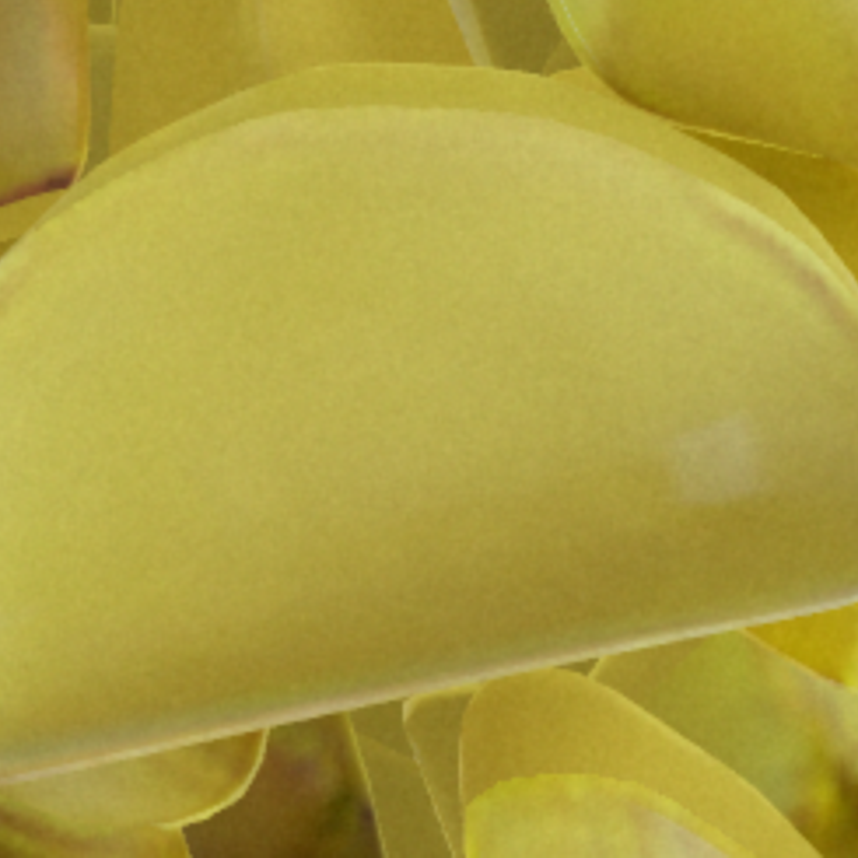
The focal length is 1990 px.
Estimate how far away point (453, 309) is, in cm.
9.1
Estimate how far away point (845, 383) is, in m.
0.093
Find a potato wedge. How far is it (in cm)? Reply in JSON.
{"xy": [471, 351], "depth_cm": 9.0}
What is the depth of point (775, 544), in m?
0.091
